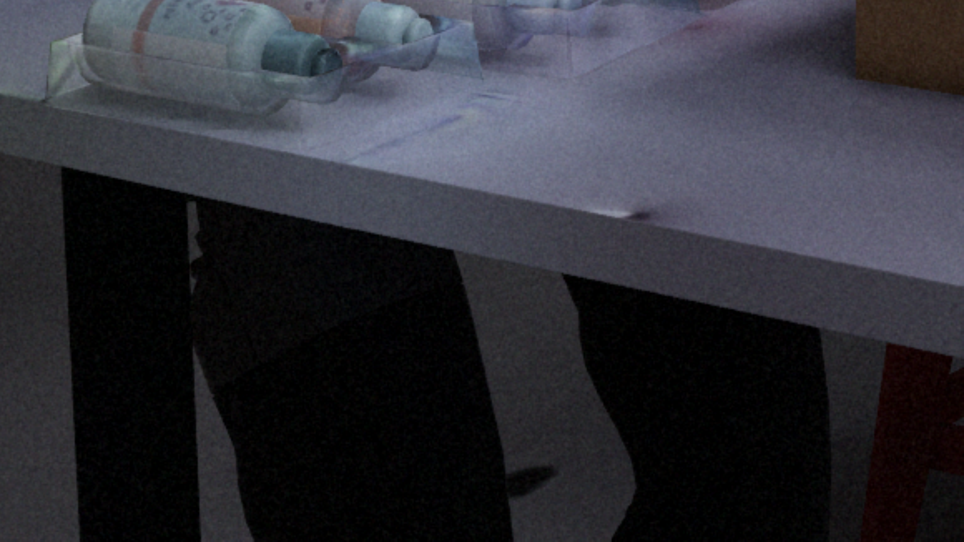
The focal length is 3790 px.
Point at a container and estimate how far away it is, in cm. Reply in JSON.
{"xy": [183, 97], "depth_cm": 102.1}
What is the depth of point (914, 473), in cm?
242.4
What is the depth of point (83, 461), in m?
1.219
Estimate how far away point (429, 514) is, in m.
1.475
